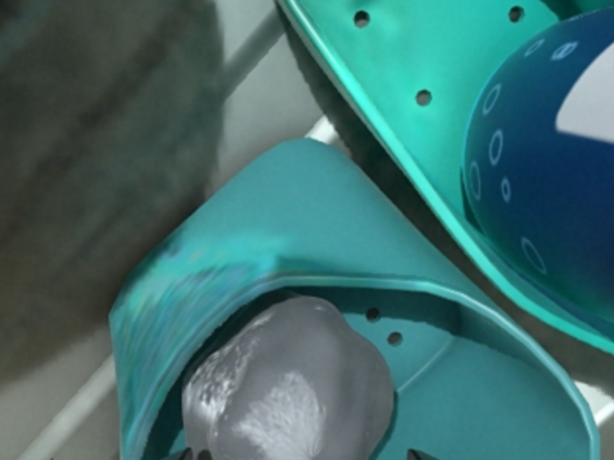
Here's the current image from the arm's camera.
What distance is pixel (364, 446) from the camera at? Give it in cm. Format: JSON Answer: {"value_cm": 20.6}
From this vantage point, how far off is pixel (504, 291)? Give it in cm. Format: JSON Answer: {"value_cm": 19.5}
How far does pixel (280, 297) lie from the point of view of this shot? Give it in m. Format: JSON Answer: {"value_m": 0.228}
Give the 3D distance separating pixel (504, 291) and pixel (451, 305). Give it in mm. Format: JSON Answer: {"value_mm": 64}
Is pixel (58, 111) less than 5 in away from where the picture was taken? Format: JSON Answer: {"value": false}
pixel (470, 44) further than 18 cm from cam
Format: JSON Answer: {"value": true}
